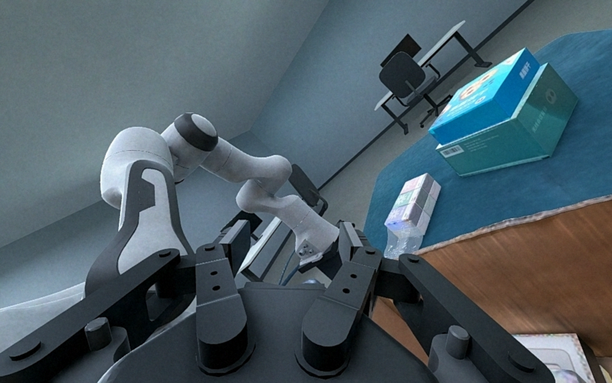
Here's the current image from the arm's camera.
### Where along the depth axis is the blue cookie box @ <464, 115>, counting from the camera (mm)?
418

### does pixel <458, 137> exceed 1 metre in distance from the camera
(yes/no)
no

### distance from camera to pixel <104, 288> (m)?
0.078

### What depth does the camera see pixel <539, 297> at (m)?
0.176

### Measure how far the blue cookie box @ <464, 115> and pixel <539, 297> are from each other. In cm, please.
35.2

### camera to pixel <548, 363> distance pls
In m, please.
0.179

